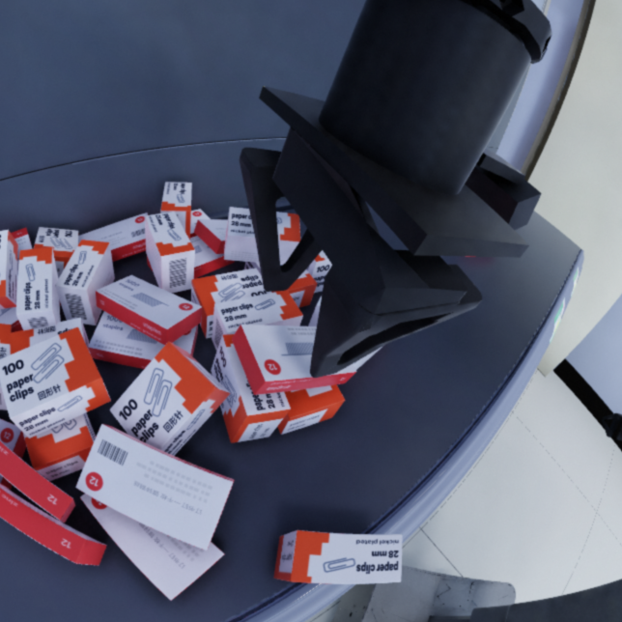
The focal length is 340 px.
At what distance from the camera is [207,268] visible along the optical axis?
26.9 cm

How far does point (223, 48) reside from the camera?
0.213 m

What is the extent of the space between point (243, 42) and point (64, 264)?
9.12 inches

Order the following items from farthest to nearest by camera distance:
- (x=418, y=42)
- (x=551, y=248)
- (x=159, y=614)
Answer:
(x=551, y=248), (x=159, y=614), (x=418, y=42)

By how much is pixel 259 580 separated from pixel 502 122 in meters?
0.896

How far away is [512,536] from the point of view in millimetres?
1010

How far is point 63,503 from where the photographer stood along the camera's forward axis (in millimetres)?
103

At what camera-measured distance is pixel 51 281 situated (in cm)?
16.7

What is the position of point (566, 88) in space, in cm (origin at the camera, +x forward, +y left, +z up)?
(111.0, -132.5, 103.3)

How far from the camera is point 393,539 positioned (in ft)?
0.440

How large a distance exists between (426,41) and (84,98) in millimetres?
237

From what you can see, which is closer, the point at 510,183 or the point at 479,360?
the point at 510,183

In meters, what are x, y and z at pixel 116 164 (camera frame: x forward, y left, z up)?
(0.229, 0.158, 0.119)

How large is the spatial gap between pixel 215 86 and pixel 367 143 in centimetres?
22.4

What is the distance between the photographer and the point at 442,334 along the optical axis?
298mm

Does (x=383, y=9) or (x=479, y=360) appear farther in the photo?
(x=479, y=360)

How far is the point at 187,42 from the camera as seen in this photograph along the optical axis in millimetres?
191
